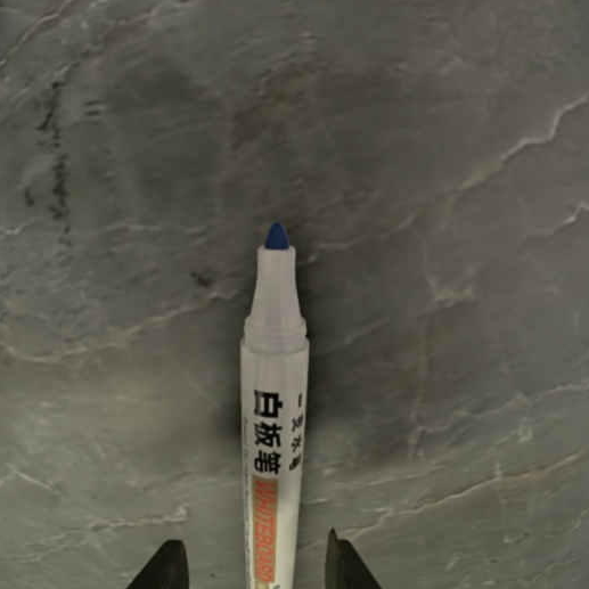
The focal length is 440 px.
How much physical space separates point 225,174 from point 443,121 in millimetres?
45

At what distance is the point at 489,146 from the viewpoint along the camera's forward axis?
84 millimetres

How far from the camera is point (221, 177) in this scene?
0.273ft

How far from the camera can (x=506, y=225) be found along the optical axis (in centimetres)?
8.9

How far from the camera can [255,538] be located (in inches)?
3.82

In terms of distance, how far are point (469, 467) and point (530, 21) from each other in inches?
4.50

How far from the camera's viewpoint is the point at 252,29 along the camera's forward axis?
0.074m

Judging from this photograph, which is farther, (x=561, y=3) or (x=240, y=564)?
(x=240, y=564)

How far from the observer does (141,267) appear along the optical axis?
0.088 m

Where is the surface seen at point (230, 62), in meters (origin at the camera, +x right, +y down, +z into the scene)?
(-0.012, -0.045, 0.076)

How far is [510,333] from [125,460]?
0.103 meters

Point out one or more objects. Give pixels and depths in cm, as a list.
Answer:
- white pen (277, 359): 8.1 cm

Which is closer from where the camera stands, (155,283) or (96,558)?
(155,283)

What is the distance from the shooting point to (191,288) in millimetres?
90

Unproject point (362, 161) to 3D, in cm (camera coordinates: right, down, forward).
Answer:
(1.4, -2.6, 8.4)

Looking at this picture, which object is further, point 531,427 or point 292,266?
point 531,427

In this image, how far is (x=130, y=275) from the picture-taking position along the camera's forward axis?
3.47 inches

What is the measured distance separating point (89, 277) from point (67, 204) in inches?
0.65
